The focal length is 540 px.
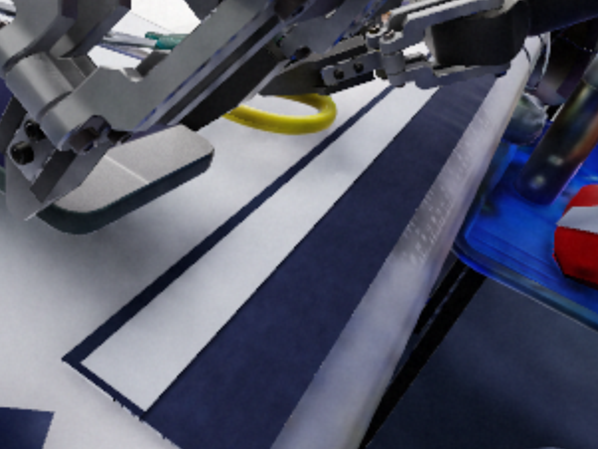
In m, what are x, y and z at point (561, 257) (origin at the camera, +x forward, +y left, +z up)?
(0.702, -0.326, -0.040)

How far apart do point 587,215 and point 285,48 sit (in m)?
0.698

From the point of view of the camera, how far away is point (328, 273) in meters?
0.218

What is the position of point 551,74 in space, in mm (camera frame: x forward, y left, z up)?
(1110, -503, 302)

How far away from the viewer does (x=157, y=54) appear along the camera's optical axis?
103 millimetres

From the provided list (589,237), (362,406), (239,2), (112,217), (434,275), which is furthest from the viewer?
(589,237)

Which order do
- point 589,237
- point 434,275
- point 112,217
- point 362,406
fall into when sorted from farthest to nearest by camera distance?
point 589,237 > point 434,275 > point 362,406 > point 112,217

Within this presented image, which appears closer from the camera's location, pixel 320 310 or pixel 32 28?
pixel 32 28

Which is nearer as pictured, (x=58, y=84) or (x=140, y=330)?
(x=58, y=84)

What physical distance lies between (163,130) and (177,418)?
10.4 centimetres

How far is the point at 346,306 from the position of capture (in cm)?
20.5

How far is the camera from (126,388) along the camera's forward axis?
15.3 cm

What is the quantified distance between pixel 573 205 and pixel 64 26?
839mm

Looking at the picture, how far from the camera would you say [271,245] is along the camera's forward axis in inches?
8.66

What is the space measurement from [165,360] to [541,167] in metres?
0.757

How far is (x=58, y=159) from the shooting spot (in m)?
0.116

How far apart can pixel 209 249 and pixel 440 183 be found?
16.1 cm

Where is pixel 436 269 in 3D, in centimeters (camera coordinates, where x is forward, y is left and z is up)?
(28.6, -7.0, -2.3)

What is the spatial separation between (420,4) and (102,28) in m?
0.184

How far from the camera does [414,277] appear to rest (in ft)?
0.831

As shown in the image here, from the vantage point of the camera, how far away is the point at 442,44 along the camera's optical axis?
10.11 inches

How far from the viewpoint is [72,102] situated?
0.094m

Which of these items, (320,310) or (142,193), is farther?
(320,310)
